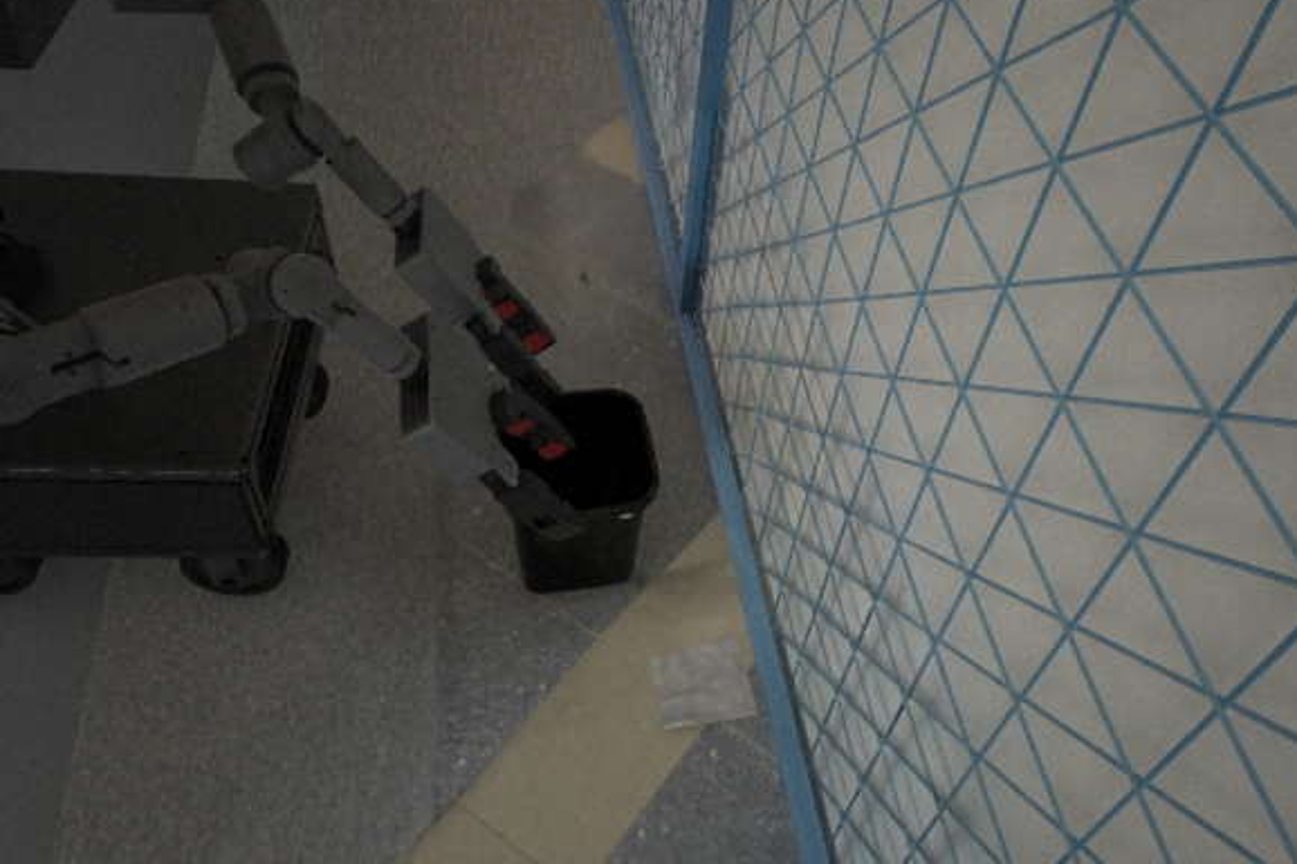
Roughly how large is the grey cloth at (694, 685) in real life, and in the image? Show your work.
Real span ≈ 13.5 cm
Edge pixels: (655, 693), (747, 675)
Apparent span = √((747 − 655)² + (693 − 675)²) = 94 px
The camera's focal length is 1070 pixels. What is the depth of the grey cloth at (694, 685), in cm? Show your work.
Distance = focal length × real span / apparent span = 1070 × 13.5 / 94 = 153.7 cm
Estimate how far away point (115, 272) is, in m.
1.377
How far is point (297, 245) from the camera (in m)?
1.445
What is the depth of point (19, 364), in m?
0.889
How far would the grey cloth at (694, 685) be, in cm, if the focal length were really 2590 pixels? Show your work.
Distance = focal length × real span / apparent span = 2590 × 13.5 / 94 = 372.0 cm
